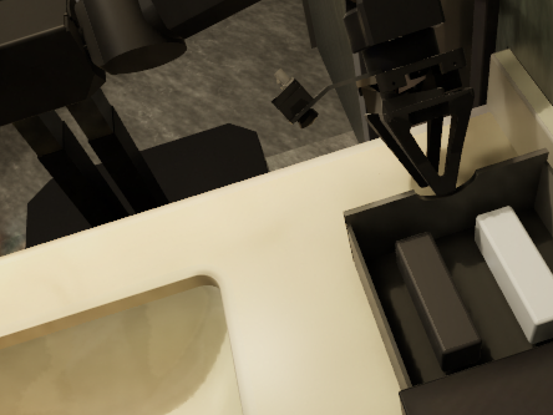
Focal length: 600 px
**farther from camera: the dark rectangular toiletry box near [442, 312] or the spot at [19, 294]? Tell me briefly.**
The spot at [19, 294].

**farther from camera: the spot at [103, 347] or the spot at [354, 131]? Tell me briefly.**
The spot at [354, 131].

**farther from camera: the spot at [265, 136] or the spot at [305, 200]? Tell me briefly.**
The spot at [265, 136].

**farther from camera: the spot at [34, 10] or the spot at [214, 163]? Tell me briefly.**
The spot at [214, 163].

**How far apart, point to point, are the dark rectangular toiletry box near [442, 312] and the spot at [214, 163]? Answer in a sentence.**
That's roughly 111.5 cm.

